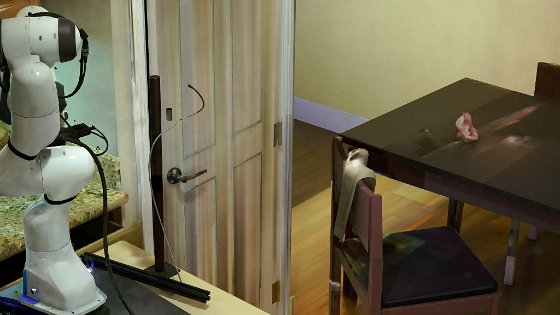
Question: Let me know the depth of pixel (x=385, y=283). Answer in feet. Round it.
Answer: About 12 feet

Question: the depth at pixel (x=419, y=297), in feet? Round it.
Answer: About 12 feet

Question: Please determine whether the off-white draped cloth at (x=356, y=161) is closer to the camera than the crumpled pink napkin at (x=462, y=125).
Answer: Yes

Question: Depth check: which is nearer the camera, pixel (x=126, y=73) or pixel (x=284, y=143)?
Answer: Pixel (x=126, y=73)

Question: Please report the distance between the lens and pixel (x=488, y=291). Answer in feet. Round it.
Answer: About 12 feet

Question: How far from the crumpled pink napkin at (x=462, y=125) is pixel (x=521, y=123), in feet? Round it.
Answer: About 1 foot

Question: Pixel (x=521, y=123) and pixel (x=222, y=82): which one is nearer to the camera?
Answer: Pixel (x=222, y=82)

